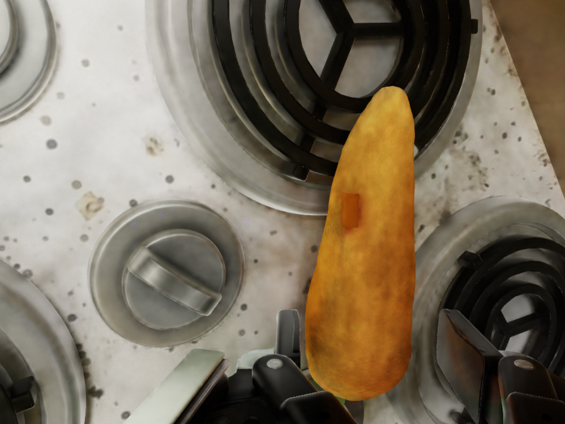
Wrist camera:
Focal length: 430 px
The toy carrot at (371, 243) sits 13.3 cm from the camera.
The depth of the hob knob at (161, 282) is 13.1 cm.
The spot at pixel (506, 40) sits 19.6 cm from the camera.
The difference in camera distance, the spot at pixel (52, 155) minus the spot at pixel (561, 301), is -8.9 cm.
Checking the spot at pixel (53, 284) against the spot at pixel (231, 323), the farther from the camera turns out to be the spot at pixel (231, 323).
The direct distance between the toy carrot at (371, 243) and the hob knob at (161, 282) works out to 6.6 cm.
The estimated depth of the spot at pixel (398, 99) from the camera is 12.8 cm.
